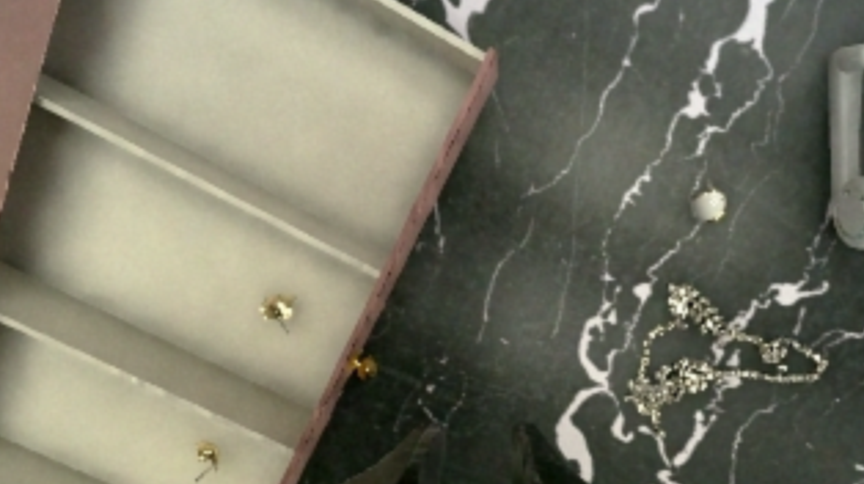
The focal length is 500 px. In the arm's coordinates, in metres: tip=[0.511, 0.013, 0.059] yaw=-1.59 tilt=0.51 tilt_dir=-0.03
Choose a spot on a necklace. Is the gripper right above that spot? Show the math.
Necklace: pixel (645, 386)
Spot straight below the gripper: (486, 343)
Error right in the picture ≈ 0.063 m
Error up in the picture ≈ -0.015 m
Picture right, in the arm's axes = (cos(yaw), sin(yaw)) = (cos(-1.59), sin(-1.59)) = (-0.019, -1.000)
Picture up, in the arm's axes = (-sin(yaw), cos(yaw)) = (1.000, -0.019)
Move = error right × picture right + error up × picture up = 0.063 × (-0.019, -1.000) + (-0.015) × (1.000, -0.019) = (-0.016, -0.063) m
Target = tip + move = (0.511, 0.013) + (-0.016, -0.063) = (0.495, -0.050) m
Distance to move = √((-0.016)² + (-0.063)²) = 0.065 m
Lined up (within 0.02 m)? 0.065 ≥ 0.02, so no
